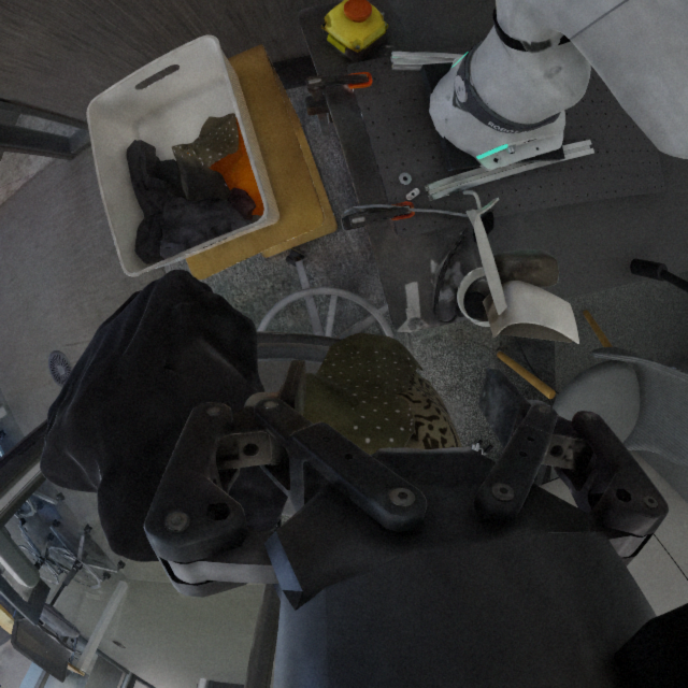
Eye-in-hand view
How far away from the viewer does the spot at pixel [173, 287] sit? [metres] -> 0.292
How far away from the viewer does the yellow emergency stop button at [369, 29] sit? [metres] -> 0.370
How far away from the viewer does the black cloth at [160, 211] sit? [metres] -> 0.601
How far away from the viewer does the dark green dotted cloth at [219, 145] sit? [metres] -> 0.550
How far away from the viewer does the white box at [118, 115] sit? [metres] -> 0.531
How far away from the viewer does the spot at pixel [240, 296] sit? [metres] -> 1.412
